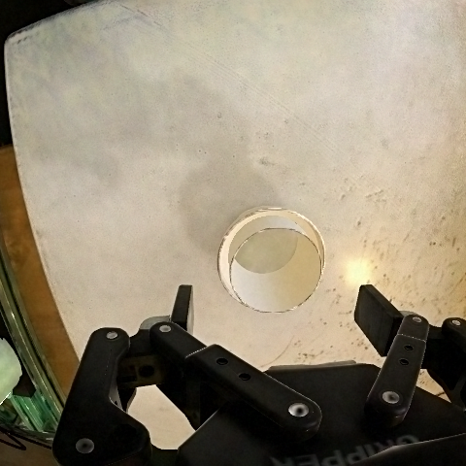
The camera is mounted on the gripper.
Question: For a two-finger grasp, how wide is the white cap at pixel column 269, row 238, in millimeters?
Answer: 69 mm

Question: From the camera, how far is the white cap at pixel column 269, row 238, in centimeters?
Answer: 25 cm

